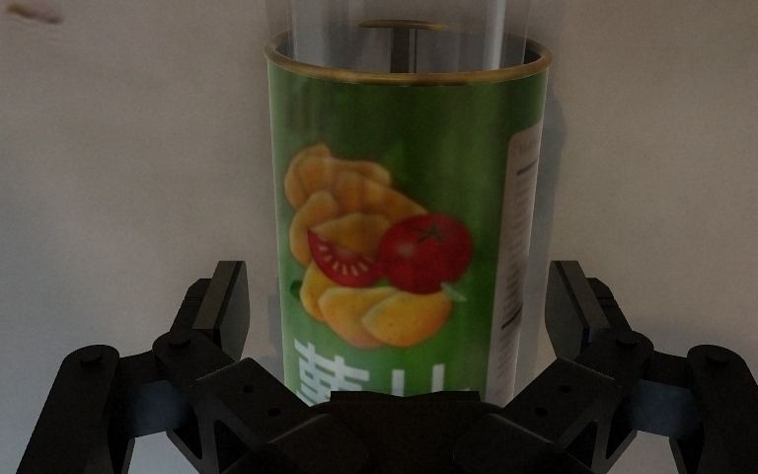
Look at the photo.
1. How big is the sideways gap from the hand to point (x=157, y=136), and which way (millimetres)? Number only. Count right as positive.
-72
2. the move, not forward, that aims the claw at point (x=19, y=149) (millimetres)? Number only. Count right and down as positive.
(-115, -31)
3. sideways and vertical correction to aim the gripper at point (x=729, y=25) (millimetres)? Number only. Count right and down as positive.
(94, -68)
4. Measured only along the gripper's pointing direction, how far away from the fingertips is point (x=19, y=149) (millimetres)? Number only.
26
